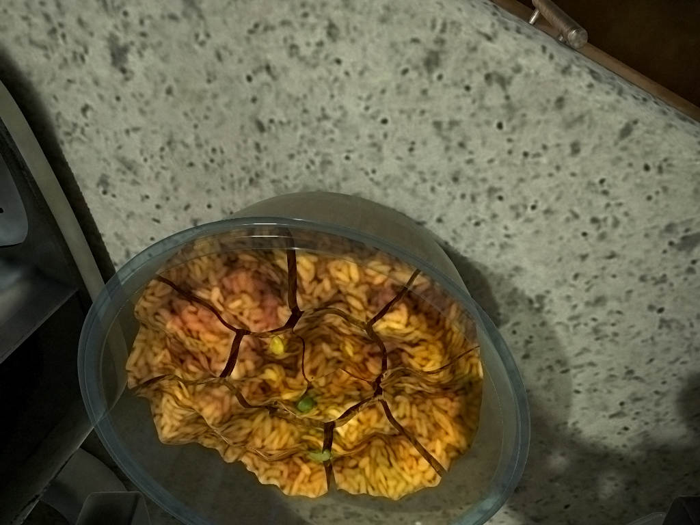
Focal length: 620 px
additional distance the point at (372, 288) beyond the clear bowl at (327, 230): 3.9 cm.
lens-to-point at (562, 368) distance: 27.9 cm.
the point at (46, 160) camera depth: 25.5 cm.
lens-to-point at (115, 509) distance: 8.3 cm.
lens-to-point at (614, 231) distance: 24.4 cm.
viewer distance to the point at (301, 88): 23.4 cm.
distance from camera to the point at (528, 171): 23.7 cm.
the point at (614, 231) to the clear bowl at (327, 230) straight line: 12.8 cm.
